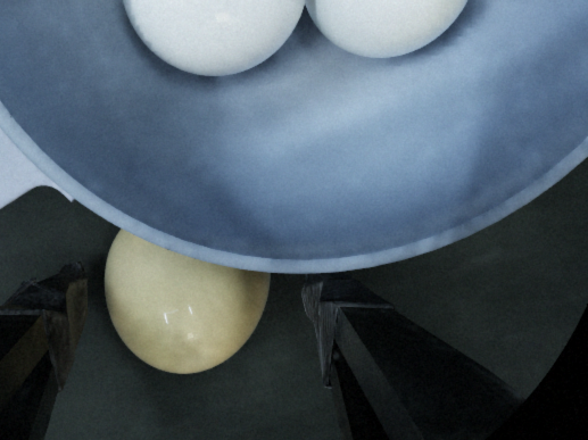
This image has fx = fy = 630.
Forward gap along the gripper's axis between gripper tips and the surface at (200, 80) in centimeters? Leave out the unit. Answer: 1.6
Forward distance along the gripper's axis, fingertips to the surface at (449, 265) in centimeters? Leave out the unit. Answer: 0.6
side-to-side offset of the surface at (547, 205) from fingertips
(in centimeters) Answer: right: 9.1
